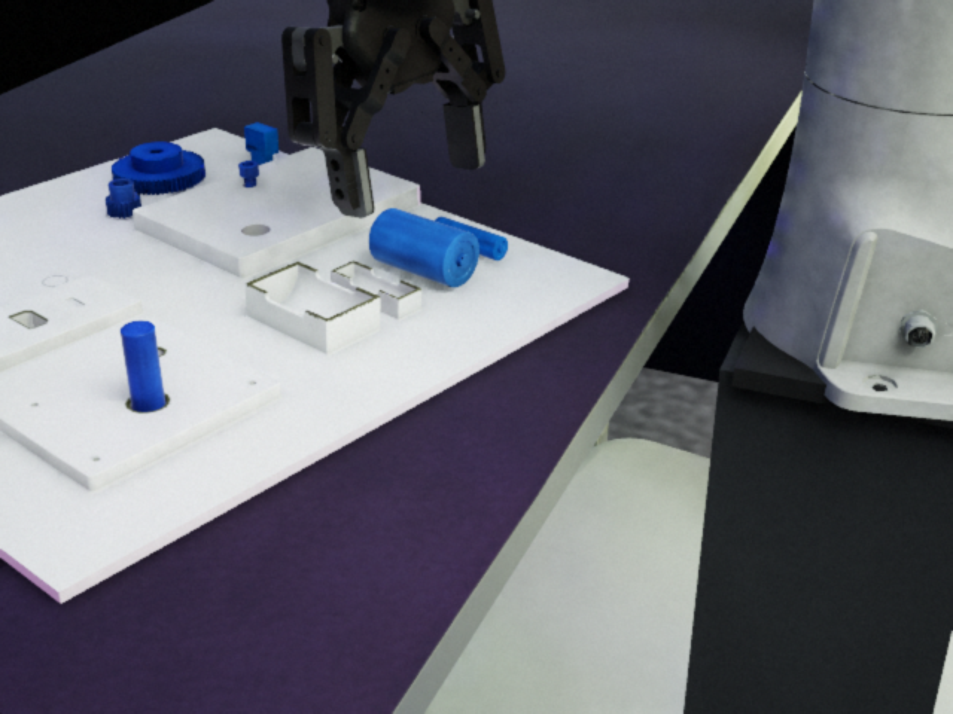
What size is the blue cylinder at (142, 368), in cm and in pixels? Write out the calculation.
Physical size: about 4.4 cm
Edges: (136, 321), (149, 411)
Size in pixels = sqrt((149 - 136)^2 + (411 - 321)^2) = 91 px
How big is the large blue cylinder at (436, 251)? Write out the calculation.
Physical size: about 6.5 cm
Edges: (370, 230), (476, 265)
Size in pixels = sqrt((476 - 370)^2 + (265 - 230)^2) = 112 px
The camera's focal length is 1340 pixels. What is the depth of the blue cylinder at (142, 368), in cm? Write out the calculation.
Depth = focal length * physical size / size in pixels = 1340 * 4.4 / 91 = 64.8 cm
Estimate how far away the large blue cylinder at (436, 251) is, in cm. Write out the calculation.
Depth = focal length * physical size / size in pixels = 1340 * 6.5 / 112 = 77.8 cm
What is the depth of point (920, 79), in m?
0.614
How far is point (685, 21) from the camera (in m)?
1.288
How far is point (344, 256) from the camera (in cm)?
80.6
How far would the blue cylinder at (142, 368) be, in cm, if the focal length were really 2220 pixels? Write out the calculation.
Depth = focal length * physical size / size in pixels = 2220 * 4.4 / 91 = 107.3 cm
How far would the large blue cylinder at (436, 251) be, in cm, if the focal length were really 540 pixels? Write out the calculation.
Depth = focal length * physical size / size in pixels = 540 * 6.5 / 112 = 31.3 cm
